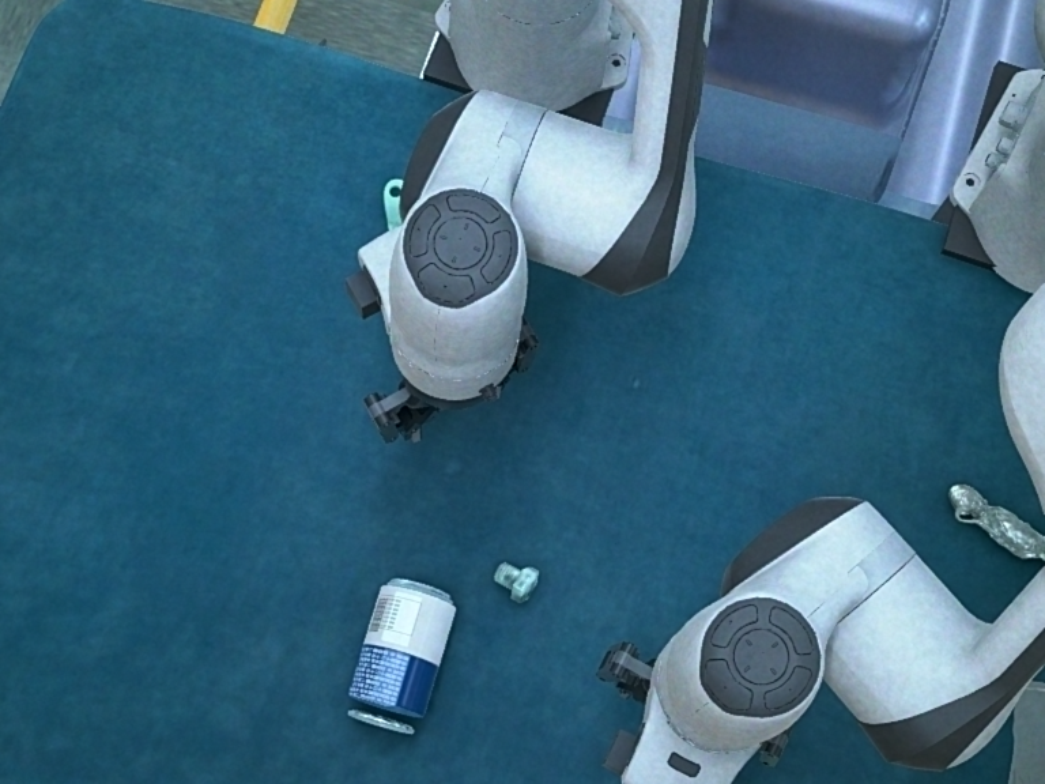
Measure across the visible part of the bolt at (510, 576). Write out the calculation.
Real size ≈ 3.4 cm
Endpoints: (496, 570), (533, 588)
Size in the image = √((533 − 496)² + (588 − 570)²) = 41 px
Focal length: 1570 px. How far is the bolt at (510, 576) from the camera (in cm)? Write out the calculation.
Depth = focal length × real size / size in the image = 1570 × 3.4 / 41 = 130.2 cm
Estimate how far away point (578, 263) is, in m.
1.007
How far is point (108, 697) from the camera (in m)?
1.281
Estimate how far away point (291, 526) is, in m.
1.329
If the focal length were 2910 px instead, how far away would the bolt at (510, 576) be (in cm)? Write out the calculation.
Depth = focal length × real size / size in the image = 2910 × 3.4 / 41 = 241.3 cm
